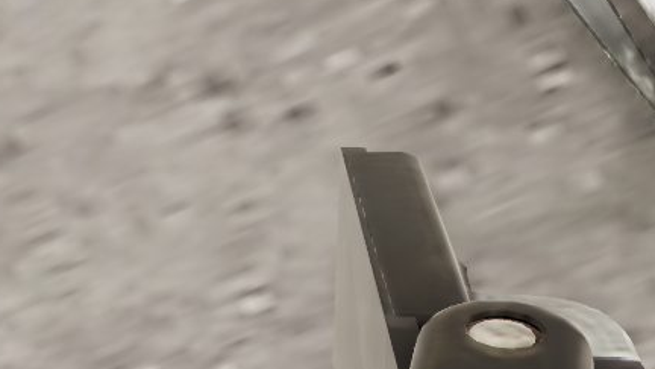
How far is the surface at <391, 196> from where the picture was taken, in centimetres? 15.9
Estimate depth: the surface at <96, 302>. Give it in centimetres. 26.1
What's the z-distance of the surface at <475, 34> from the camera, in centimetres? 24.7
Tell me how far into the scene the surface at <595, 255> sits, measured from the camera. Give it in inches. 10.4
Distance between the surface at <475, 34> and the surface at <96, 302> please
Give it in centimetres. 6.5
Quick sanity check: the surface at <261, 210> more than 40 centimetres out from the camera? no
